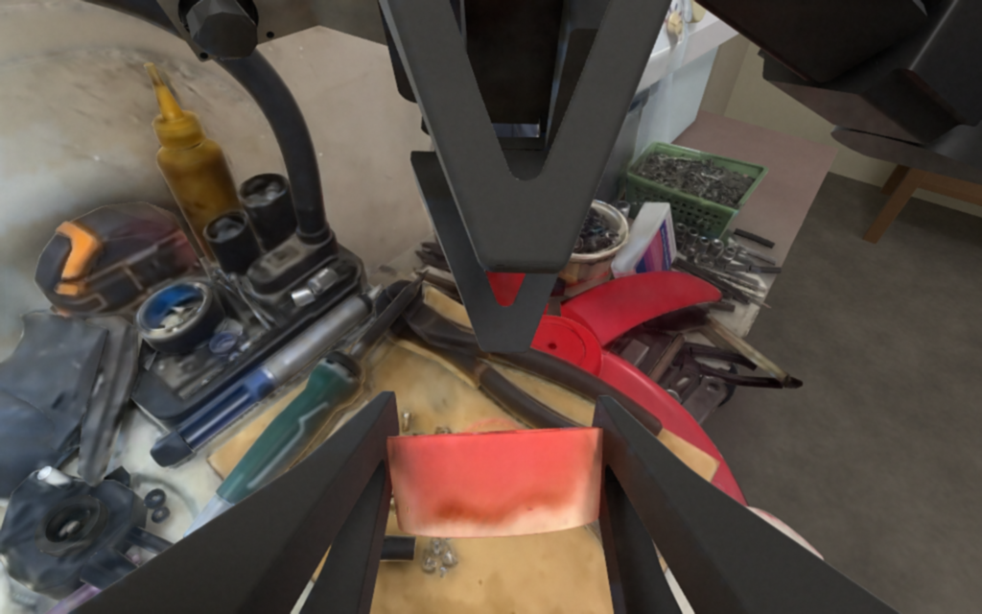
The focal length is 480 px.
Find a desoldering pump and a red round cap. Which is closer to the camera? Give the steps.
Desoldering pump: pixel (228, 407), depth ≈ 30.6 cm
Red round cap: pixel (479, 465), depth ≈ 8.4 cm
Depths: 8.4 < 30.6
Closer: red round cap
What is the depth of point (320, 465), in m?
0.074
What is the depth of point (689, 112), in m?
0.891
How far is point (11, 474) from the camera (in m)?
0.272
